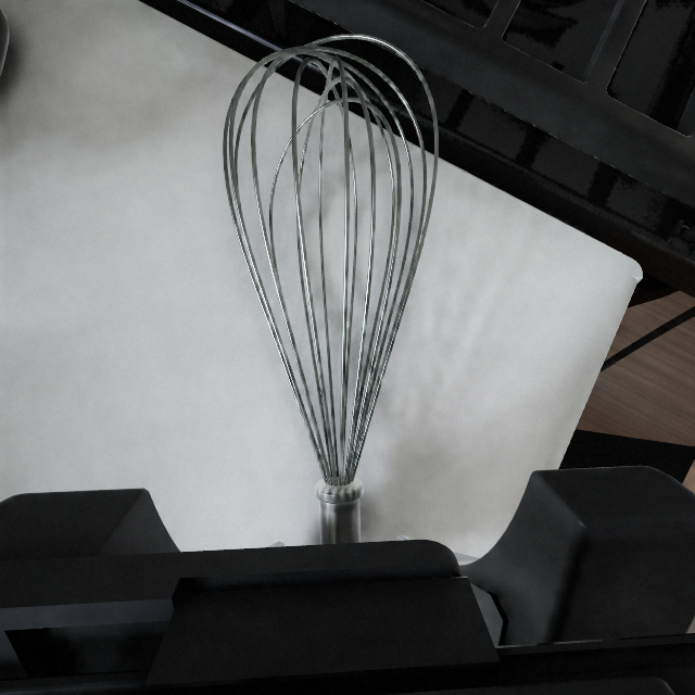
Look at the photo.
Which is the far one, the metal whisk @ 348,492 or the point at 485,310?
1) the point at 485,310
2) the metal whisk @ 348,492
1) the point at 485,310
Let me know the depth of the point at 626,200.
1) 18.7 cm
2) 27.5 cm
1) 18.7 cm
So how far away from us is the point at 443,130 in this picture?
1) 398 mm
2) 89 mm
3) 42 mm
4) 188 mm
4) 188 mm
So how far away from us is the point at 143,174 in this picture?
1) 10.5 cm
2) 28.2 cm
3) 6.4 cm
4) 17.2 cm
4) 17.2 cm
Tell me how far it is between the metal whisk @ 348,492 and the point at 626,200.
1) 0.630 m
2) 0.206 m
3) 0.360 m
2) 0.206 m
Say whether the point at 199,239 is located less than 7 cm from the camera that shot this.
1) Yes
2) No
2) No
